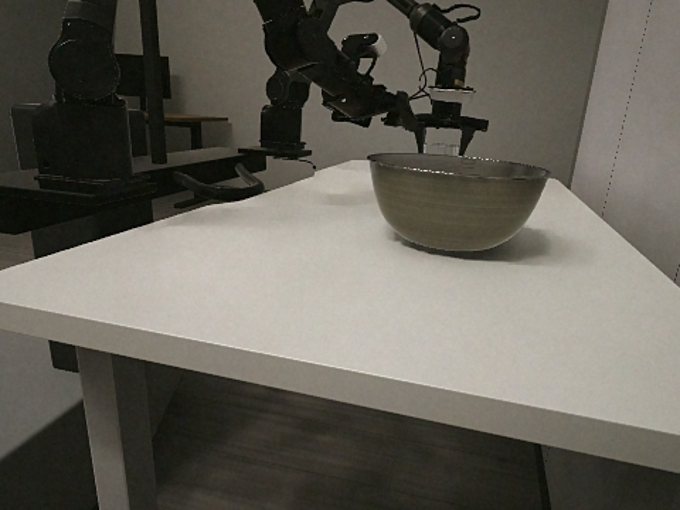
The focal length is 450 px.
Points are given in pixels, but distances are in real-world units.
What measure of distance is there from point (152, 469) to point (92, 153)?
1.148ft

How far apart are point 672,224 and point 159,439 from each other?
1.282 meters

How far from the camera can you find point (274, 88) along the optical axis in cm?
105.3

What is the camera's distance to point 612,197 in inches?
33.52

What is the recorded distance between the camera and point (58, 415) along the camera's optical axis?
87.1cm

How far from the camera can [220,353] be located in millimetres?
304

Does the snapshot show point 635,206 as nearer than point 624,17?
Yes

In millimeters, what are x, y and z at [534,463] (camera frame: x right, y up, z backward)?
(535, -572, -1206)

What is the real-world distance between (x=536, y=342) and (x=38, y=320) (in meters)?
0.361

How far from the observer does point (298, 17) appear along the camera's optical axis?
570mm

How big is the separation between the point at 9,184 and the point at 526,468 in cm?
127.4

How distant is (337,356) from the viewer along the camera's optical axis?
0.957ft

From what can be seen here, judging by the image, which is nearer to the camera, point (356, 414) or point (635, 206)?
point (635, 206)

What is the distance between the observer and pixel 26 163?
0.877 metres

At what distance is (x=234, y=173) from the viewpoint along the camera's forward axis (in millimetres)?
1061

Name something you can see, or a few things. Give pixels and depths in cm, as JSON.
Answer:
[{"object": "metal container", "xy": [408, 197], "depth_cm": 47.9}]

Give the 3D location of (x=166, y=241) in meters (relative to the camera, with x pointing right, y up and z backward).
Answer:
(-0.188, 0.015, -0.509)

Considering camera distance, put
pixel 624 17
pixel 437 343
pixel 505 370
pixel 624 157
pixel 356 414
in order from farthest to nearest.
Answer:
pixel 356 414 → pixel 624 17 → pixel 624 157 → pixel 437 343 → pixel 505 370
